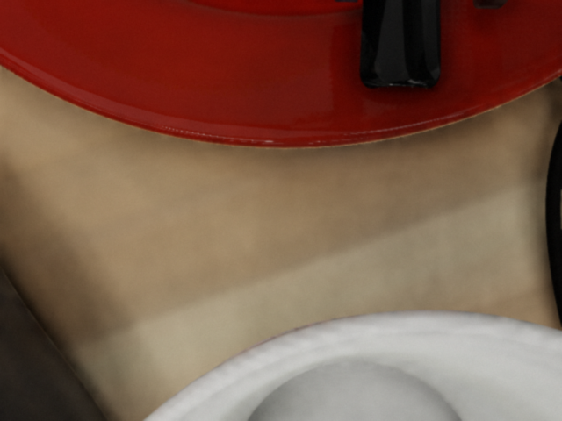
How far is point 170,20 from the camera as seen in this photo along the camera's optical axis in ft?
0.540

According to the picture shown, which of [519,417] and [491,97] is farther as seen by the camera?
[491,97]

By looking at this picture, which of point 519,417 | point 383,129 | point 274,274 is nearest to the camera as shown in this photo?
point 519,417

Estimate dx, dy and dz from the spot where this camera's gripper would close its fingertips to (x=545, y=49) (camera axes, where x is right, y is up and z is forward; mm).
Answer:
(31, -21, -5)

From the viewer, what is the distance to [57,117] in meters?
0.179

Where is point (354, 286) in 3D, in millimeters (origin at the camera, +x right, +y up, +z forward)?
(20, -20, 169)

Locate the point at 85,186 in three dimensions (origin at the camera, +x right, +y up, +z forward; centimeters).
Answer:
(-5.5, 0.7, 17.6)

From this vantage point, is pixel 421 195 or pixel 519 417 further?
pixel 421 195

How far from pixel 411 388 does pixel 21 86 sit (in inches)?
5.33

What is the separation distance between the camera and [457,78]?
152mm

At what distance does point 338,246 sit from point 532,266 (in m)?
0.052

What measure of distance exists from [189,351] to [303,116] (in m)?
0.069

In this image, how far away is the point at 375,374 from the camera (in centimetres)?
13.7

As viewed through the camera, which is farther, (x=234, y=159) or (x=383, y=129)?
(x=234, y=159)

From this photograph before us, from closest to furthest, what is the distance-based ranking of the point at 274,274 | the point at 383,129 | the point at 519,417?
1. the point at 519,417
2. the point at 383,129
3. the point at 274,274

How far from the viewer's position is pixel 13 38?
0.157 metres

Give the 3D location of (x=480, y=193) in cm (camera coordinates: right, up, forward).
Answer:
(5.5, 0.5, 17.1)

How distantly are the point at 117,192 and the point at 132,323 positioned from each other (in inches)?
1.43

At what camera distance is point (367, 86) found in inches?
5.93

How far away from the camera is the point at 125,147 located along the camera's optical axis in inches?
6.98

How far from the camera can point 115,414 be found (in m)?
0.166

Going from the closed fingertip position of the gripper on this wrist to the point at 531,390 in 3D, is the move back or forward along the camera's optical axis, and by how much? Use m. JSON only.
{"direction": "back", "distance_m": 0.075}

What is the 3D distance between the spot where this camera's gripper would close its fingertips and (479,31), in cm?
2.2

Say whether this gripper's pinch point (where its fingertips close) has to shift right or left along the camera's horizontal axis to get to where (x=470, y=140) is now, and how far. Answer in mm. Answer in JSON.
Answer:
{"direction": "right", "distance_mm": 19}

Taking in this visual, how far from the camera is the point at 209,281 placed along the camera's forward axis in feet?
0.559

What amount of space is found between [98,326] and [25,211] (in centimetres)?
3.9
